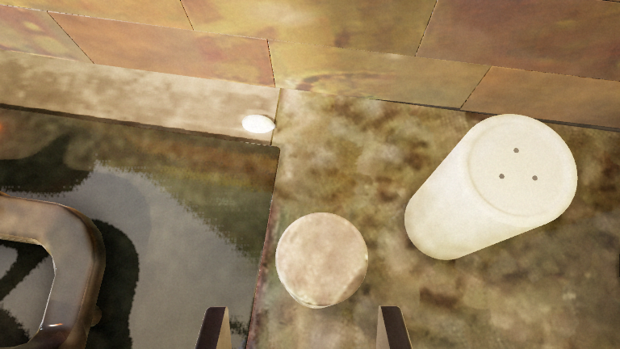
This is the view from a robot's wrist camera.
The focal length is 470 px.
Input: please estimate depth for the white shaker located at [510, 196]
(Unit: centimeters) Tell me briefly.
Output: Somewhere near 14.5 cm.
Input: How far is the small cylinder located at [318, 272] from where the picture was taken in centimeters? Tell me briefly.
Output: 14.7 cm or so.
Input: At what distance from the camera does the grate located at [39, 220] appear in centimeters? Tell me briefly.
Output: Roughly 19.7 cm from the viewpoint.
